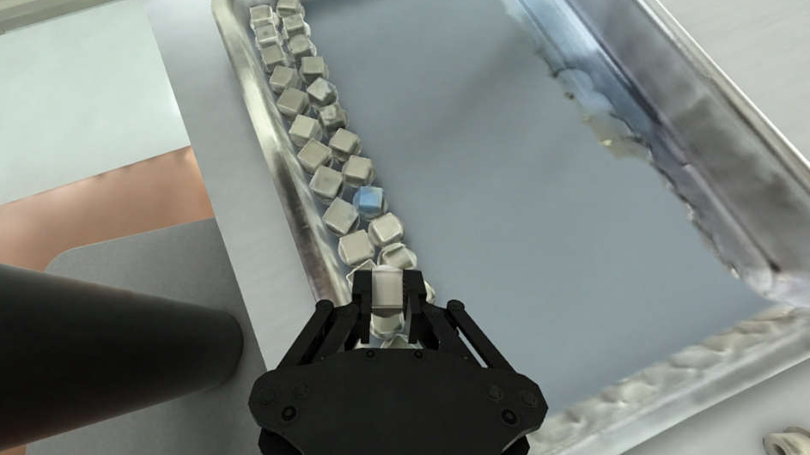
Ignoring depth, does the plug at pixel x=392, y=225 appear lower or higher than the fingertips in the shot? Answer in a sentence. The plug at pixel x=392, y=225 is higher in the shot.
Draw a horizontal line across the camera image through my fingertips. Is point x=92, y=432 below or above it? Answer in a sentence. In the camera image, point x=92, y=432 is below the fingertips.
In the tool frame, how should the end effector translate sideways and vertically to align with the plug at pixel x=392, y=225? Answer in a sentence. To center the plug at pixel x=392, y=225 on the tool axis, the gripper moves 0.008 meters right and 0.014 meters down.
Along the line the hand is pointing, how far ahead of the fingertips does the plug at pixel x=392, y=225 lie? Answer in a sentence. For the fingertips to be even with the plug at pixel x=392, y=225, the arm must advance 0.073 meters.
